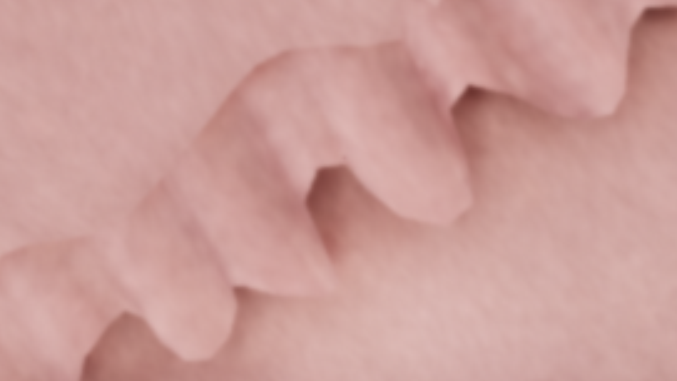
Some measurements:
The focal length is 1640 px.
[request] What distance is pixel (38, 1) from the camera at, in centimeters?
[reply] 11 cm
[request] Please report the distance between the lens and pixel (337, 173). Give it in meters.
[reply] 0.11 m
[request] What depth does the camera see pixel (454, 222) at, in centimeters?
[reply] 11 cm
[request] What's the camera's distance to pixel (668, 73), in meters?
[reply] 0.11 m
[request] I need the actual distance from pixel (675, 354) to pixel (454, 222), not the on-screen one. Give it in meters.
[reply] 0.02 m
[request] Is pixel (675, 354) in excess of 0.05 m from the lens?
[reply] Yep
